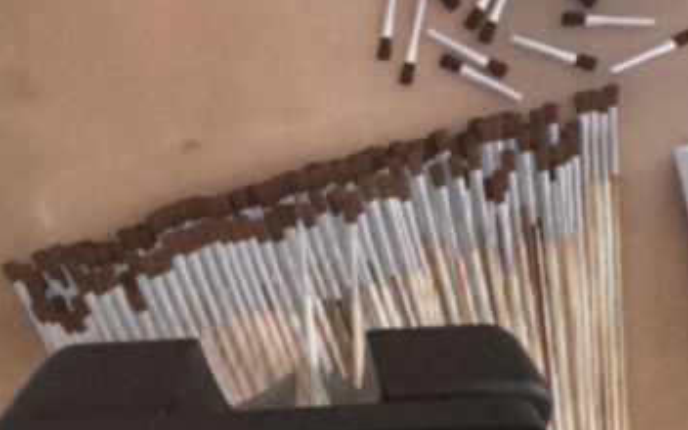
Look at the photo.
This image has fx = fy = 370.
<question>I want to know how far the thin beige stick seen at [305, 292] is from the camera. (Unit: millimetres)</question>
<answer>approx. 147 millimetres</answer>
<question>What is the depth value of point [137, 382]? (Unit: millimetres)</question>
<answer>approx. 44 millimetres</answer>
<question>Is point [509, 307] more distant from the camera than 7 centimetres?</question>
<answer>yes</answer>
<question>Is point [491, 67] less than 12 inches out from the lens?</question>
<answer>yes</answer>
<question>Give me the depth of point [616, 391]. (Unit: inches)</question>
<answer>approx. 7.5 inches</answer>
